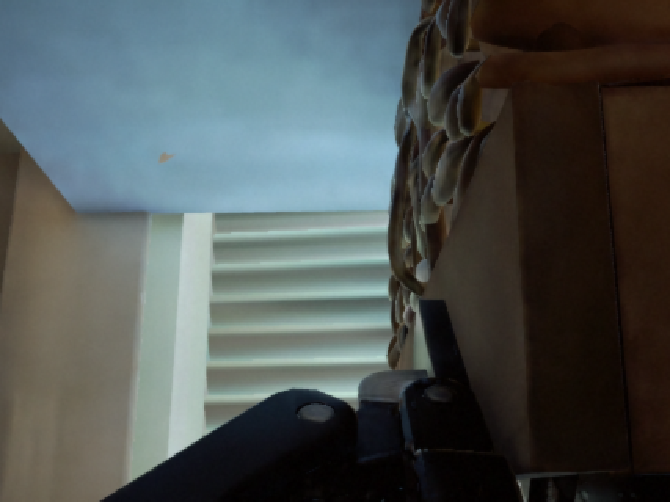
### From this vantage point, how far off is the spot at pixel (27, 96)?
38.6 cm from the camera.

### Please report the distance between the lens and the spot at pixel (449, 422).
Maybe 11.8 cm.

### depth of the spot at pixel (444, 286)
Somewhere near 16.6 cm.

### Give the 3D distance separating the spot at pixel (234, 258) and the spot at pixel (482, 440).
About 41.1 cm.

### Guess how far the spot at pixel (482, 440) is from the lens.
I'd estimate 11.4 cm.

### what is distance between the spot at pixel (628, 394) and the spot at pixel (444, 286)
~7.4 cm

